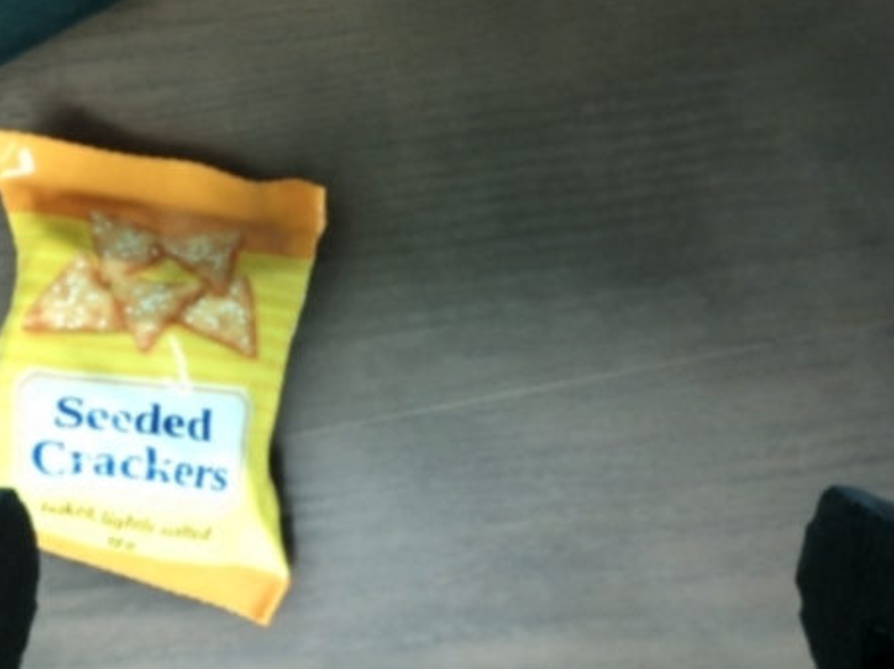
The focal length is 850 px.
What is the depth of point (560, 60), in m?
0.179
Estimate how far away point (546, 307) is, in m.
0.173
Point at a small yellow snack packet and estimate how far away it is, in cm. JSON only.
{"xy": [121, 276], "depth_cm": 14.8}
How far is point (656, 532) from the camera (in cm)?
16.7
